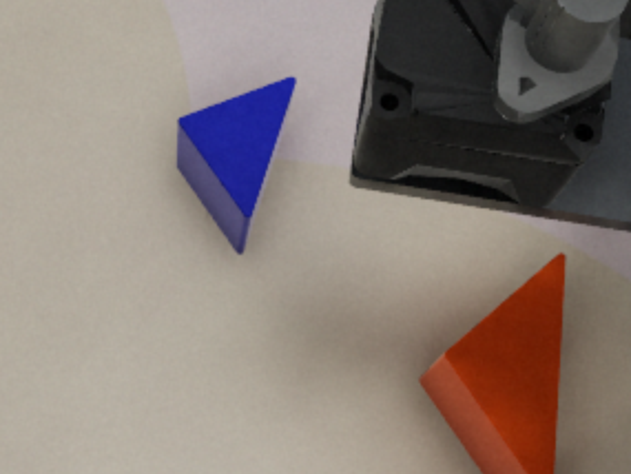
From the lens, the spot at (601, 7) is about 11.5 centimeters away.
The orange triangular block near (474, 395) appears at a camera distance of 24.7 centimeters.
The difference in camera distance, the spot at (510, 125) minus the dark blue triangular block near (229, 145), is -13.5 centimeters.
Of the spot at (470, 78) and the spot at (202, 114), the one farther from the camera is the spot at (202, 114).
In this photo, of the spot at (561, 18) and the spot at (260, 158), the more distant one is the spot at (260, 158).
